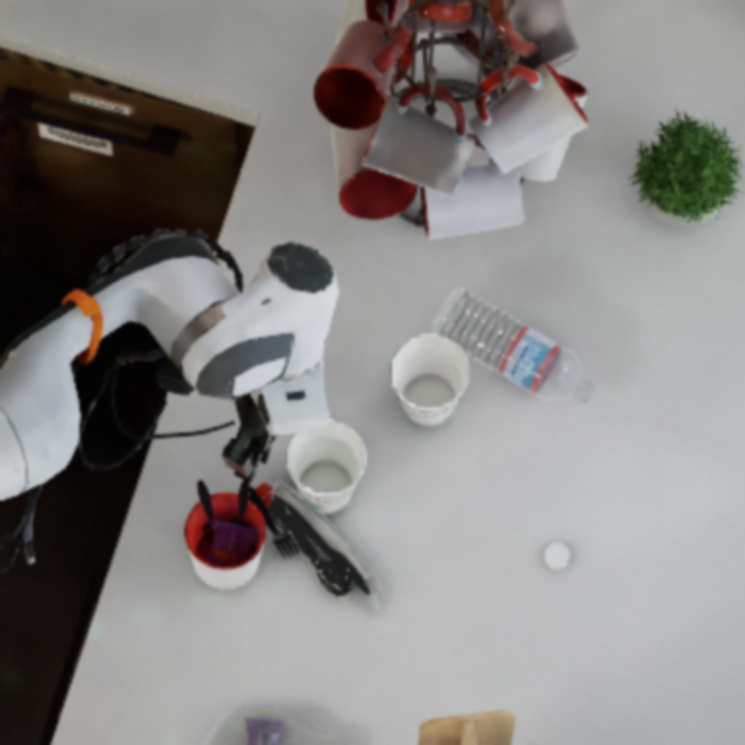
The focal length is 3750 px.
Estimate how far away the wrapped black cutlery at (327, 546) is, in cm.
416.7
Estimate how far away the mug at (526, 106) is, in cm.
412.5
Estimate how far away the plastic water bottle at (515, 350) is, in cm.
422.7
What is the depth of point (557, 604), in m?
4.183
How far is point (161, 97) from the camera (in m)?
4.410
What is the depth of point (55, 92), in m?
4.469
